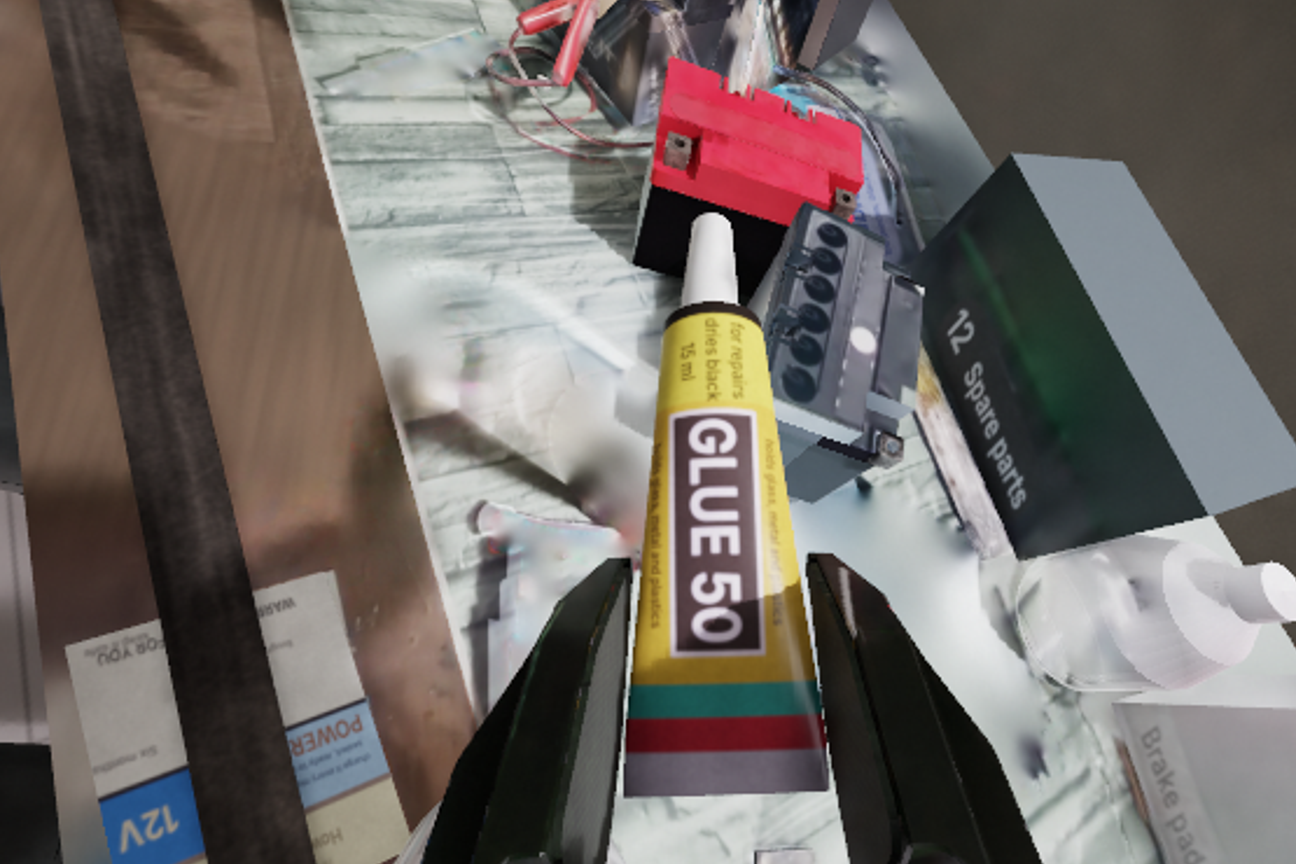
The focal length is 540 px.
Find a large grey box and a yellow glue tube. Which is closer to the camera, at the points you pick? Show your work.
Large grey box: pixel (1026, 367), depth: about 32.0 cm
Yellow glue tube: pixel (725, 687), depth: about 8.7 cm
Comparison: 8.7 < 32.0
Closer: yellow glue tube
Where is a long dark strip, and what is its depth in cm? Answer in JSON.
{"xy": [113, 185], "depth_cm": 25.7}
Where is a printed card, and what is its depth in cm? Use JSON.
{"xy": [150, 790], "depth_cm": 19.2}
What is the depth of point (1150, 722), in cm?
31.1
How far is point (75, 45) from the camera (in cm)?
27.5
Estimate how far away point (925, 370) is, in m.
0.375
